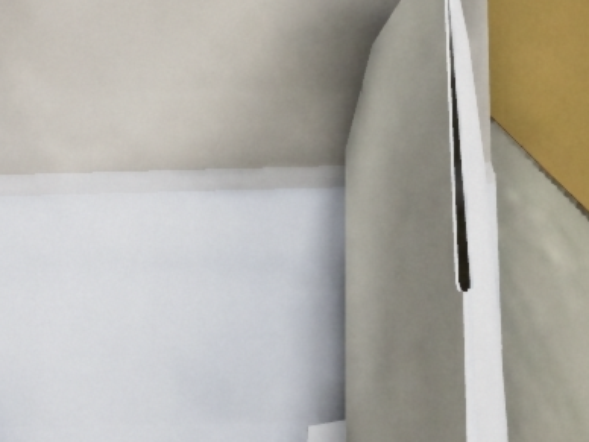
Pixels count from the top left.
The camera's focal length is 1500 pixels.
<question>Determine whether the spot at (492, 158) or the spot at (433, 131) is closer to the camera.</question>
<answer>the spot at (433, 131)</answer>
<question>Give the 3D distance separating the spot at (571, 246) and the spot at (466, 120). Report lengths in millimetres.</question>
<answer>approx. 45 millimeters</answer>
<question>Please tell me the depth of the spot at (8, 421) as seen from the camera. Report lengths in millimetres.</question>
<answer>approx. 284 millimeters</answer>
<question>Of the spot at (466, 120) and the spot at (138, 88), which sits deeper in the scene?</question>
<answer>the spot at (138, 88)</answer>
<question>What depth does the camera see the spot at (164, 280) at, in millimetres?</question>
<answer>approx. 295 millimeters</answer>
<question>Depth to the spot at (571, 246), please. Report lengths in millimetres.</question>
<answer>approx. 292 millimeters</answer>
